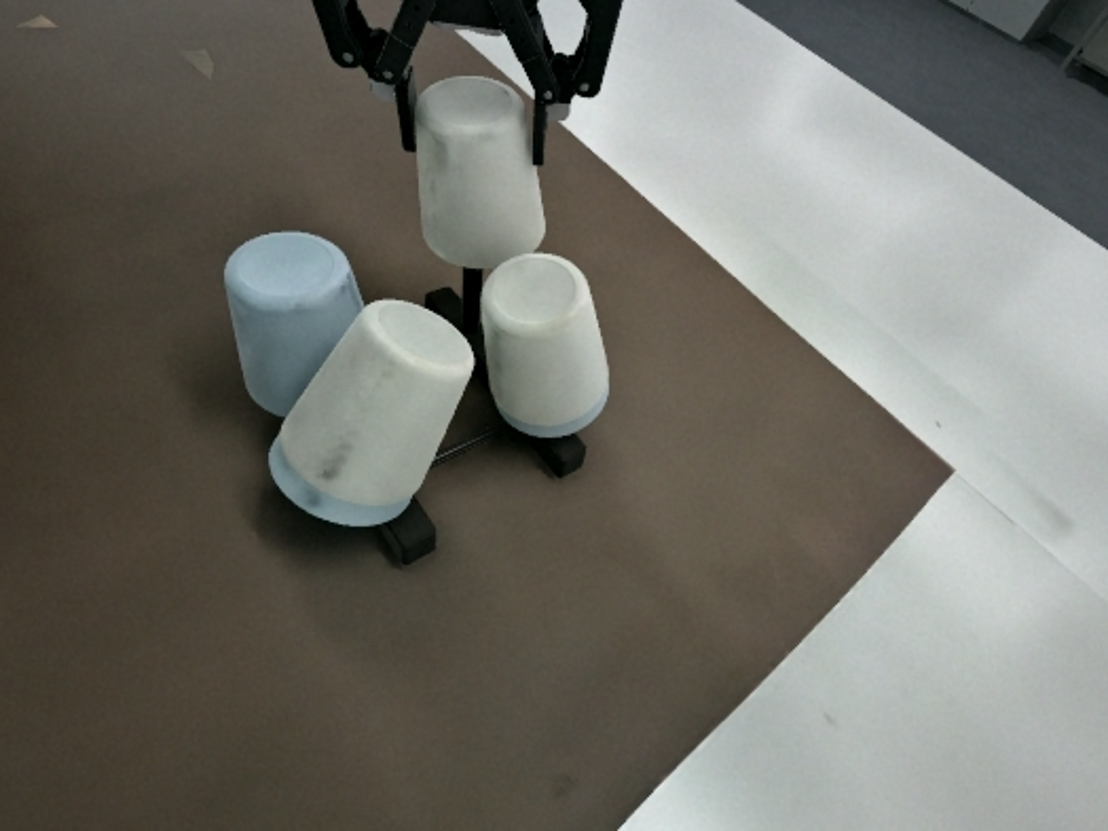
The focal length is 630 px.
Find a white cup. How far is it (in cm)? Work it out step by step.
Position in the image: (493, 153)
Opposite edges: (418, 176), (536, 167)
Size in pixels = √((536 - 418)² + (176 - 167)²) = 118 px
True size ≈ 6.5 cm
Distance from the camera = focal length × true size / size in pixels = 630 × 6.5 / 118 = 34.7 cm
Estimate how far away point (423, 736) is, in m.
0.308
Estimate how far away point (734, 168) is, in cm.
74.4
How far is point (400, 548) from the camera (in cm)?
34.3
